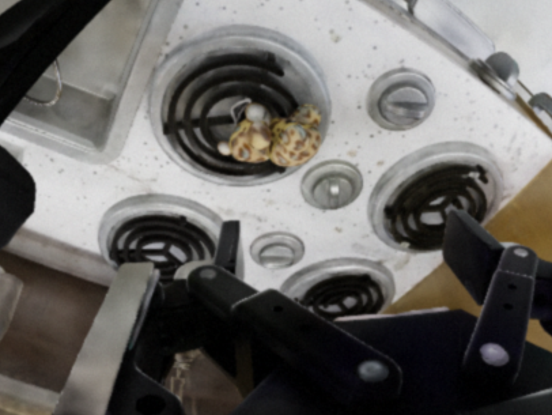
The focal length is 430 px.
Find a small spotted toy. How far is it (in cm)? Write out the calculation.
Location: (279, 142)
Edge pixels: (235, 128), (320, 138)
Apparent size = sqrt((320 - 235)^2 + (138 - 128)^2) = 86 px
True size ≈ 5.6 cm
Distance from the camera = focal length * true size / apparent size = 430 * 5.6 / 86 = 28.0 cm
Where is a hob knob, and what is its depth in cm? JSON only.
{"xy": [411, 109], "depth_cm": 28.7}
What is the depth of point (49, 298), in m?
0.407
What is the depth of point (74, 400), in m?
0.065
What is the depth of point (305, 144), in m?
0.256
